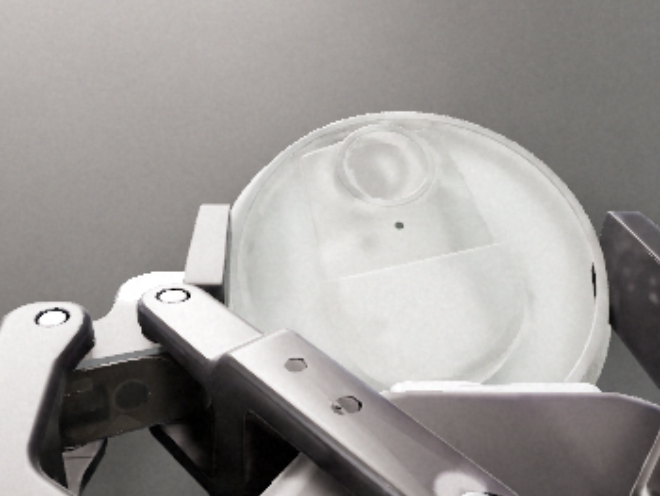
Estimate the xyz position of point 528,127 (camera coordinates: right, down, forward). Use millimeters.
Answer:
(65, -40, 240)

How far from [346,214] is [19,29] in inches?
6.42

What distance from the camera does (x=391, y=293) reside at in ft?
0.488

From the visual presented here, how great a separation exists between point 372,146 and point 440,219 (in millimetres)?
25

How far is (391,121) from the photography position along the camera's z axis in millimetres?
183

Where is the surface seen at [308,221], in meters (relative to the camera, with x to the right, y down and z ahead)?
(-0.005, -0.006, 0.168)

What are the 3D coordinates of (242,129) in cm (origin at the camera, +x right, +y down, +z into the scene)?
(-2.9, -3.9, 23.3)

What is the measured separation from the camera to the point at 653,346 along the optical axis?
5.58 inches

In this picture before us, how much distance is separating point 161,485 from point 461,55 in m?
0.176

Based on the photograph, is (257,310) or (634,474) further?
(257,310)

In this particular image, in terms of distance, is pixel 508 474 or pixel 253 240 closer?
pixel 508 474

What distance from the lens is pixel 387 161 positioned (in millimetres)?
172

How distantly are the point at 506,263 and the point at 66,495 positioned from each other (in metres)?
0.106

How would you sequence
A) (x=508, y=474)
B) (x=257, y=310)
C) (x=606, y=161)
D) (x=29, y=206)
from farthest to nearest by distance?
1. (x=606, y=161)
2. (x=29, y=206)
3. (x=257, y=310)
4. (x=508, y=474)

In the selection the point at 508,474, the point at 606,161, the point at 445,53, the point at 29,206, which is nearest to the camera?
the point at 508,474

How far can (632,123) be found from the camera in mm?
243

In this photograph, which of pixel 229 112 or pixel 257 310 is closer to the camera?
pixel 257 310

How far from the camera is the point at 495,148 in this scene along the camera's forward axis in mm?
183

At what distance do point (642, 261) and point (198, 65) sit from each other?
0.534 feet

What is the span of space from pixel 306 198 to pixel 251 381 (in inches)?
3.40

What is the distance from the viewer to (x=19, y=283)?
0.652 ft

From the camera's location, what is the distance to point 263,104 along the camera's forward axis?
239mm

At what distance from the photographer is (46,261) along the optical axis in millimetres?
203
